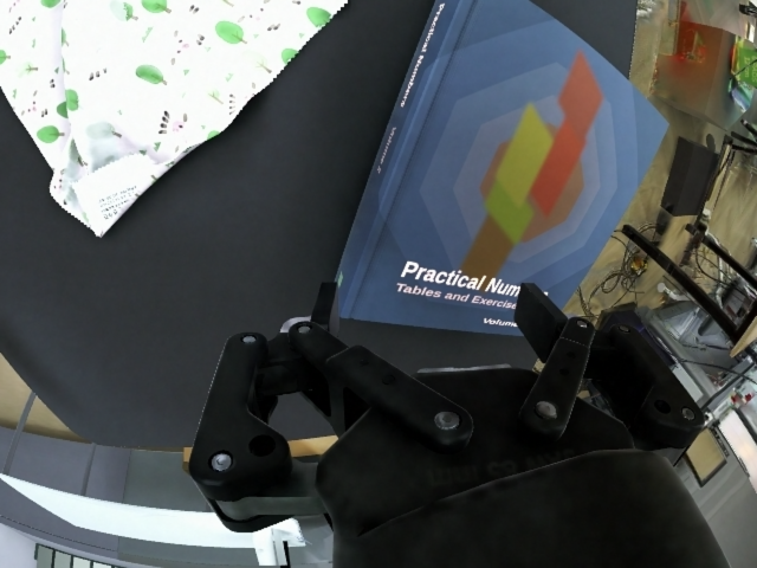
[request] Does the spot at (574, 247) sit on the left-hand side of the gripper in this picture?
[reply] no
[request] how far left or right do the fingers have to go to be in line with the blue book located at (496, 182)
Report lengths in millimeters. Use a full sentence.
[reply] I need to move sideways to line up with the blue book located at (496, 182), and the move is 51 mm right.
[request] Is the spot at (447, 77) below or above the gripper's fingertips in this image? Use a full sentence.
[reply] The spot at (447, 77) appears above the gripper's fingertips in the image.
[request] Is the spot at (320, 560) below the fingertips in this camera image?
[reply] Yes.
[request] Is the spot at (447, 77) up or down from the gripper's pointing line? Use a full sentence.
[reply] In the tool frame, the vertical direction toward the spot at (447, 77) is up.
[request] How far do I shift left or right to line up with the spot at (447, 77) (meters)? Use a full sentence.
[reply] Taken left-right from the claw, the spot at (447, 77) is located 0.014 m right.
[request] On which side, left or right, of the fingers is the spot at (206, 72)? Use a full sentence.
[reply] Relative to my fingers, the spot at (206, 72) is on my left.
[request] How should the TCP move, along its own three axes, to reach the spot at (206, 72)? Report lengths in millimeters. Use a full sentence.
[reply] Measured from the fingertips in the gripper frame, the spot at (206, 72) lies 123 mm left, 119 mm up and 48 mm forward.
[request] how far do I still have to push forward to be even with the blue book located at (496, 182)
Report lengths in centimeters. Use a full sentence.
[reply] For the fingertips to be even with the blue book located at (496, 182), the arm must advance 5.3 cm.
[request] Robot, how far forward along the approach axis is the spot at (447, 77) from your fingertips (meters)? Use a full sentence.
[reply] The axial distance from the jaws to the spot at (447, 77) is 0.035 m.
